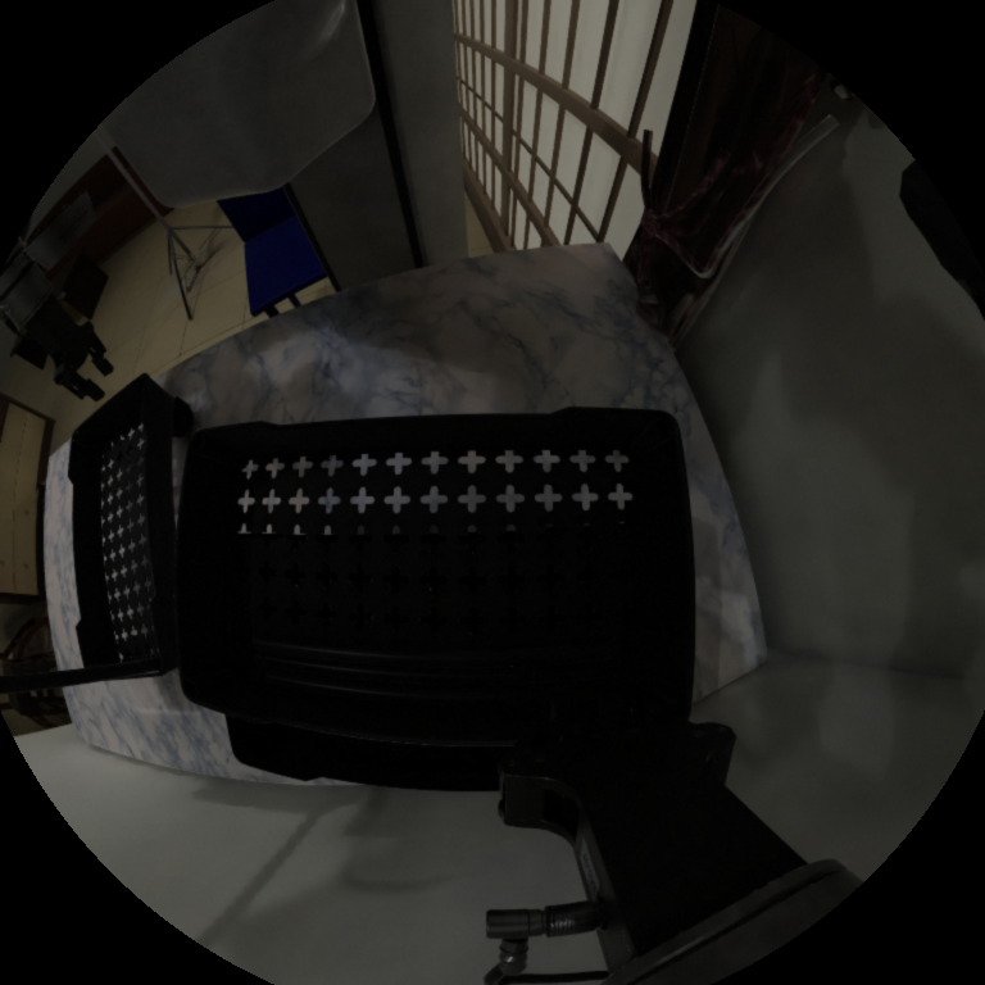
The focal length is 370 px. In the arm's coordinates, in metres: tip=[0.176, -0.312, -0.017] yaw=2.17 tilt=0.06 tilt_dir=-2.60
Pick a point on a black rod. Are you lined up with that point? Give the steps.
Black rod: at (372, 654)
Where the gripper would land: (562, 678)
Gap right in the image ≈ -0.127 m
Gap up in the image ≈ 0.015 m
Image right, in the arm's axes = (cos(yaw), sin(yaw)) = (cos(2.17), sin(2.17)) = (-0.564, 0.826)
Image up, in the arm's axes = (-sin(yaw), cos(yaw)) = (-0.826, -0.564)
Move = gap right × image right + gap up × image up = -0.127 × (-0.564, 0.826) + 0.015 × (-0.826, -0.564) = (0.059, -0.113) m
Goal = tip + move = (0.176, -0.312) + (0.059, -0.113) = (0.235, -0.425) m
Distance to move = √(0.059² + (-0.113)²) = 0.127 m
Lined up (within 0.02 m)? 0.127 ≥ 0.02, so no
